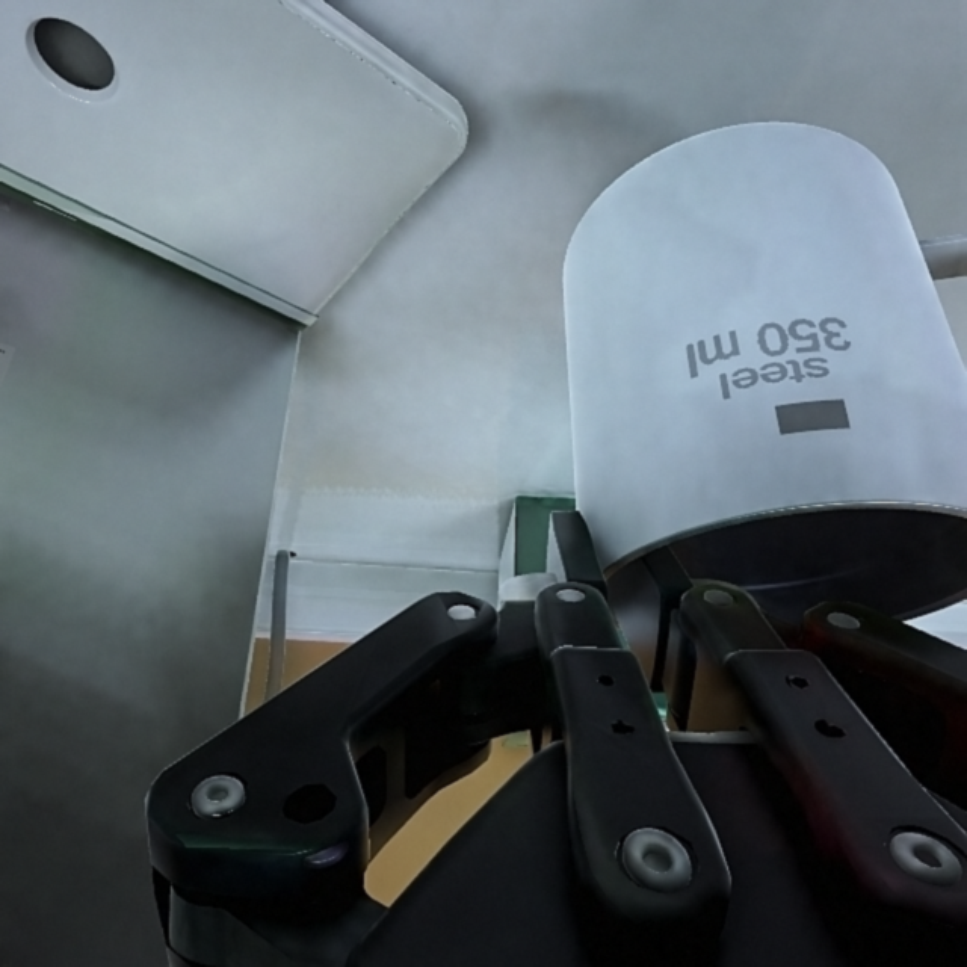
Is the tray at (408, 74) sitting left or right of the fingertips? left
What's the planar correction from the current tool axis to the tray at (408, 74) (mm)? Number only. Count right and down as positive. [-41, -101]
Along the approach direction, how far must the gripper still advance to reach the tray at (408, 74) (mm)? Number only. 56
